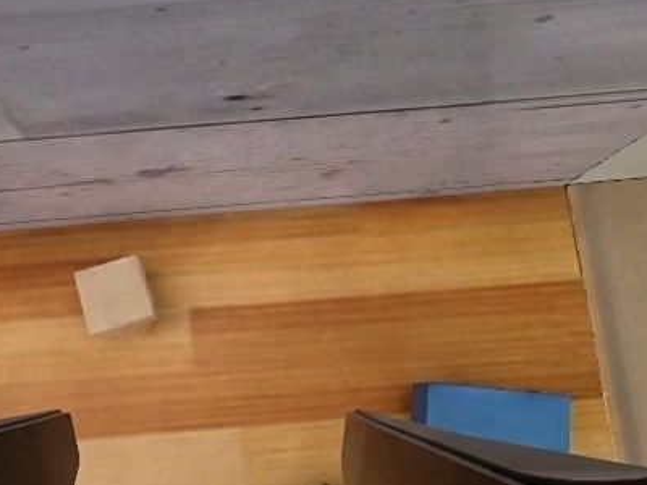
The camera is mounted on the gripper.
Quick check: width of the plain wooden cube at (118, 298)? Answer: roughly 3.0 cm
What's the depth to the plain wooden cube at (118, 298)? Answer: roughly 29.6 cm
